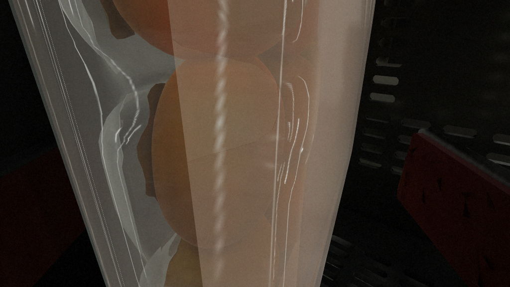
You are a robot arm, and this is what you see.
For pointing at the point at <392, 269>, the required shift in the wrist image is down.
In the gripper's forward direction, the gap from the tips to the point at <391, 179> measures 18 cm.
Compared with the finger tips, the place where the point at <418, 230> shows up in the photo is lower.
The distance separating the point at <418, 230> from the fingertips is 28 cm.
